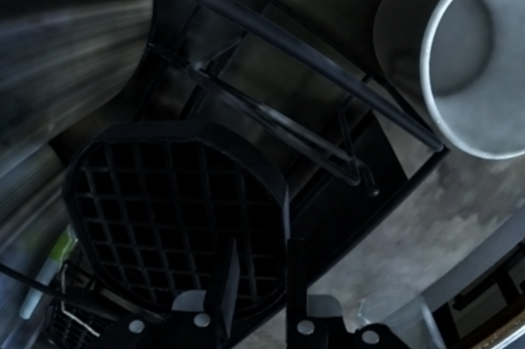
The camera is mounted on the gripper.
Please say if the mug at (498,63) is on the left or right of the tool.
The answer is right.
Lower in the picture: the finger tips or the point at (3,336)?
In the picture, the point at (3,336) appears lower than the finger tips.
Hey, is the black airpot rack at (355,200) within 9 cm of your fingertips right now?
yes
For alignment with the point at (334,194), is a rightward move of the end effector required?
yes
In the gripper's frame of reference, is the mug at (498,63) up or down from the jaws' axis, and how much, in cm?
In the end effector's frame, the vertical correction needed to align with the mug at (498,63) is 6.4 cm up.
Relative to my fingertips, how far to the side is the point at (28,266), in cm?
For the point at (28,266): 17.2 cm to the left.
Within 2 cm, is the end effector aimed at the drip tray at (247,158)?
no
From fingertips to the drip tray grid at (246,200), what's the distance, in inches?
Estimated at 0.9 in.
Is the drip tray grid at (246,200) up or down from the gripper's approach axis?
In gripper coordinates, pointing straight at the drip tray grid at (246,200) requires the gripper to move up.
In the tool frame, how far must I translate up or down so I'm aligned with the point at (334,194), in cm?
In the gripper frame, the vertical correction needed to align with the point at (334,194) is 1.4 cm down.
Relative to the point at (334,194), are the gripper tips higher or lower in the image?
In the image, the gripper tips appear lower than the point at (334,194).
